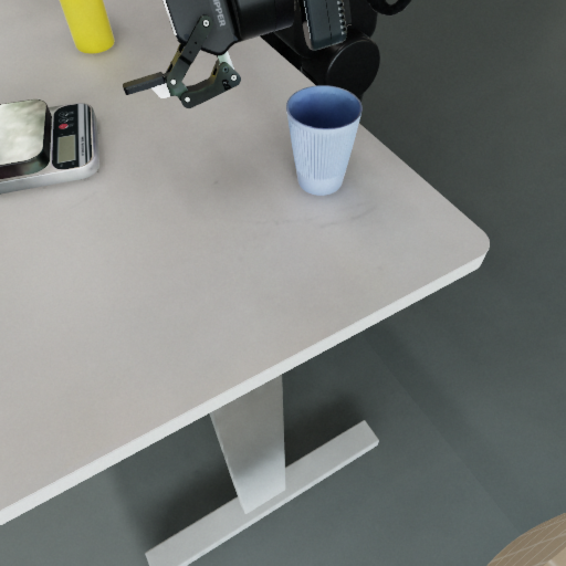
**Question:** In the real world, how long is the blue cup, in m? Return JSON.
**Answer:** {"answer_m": 0.121}

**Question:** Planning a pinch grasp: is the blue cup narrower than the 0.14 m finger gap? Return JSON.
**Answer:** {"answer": true}

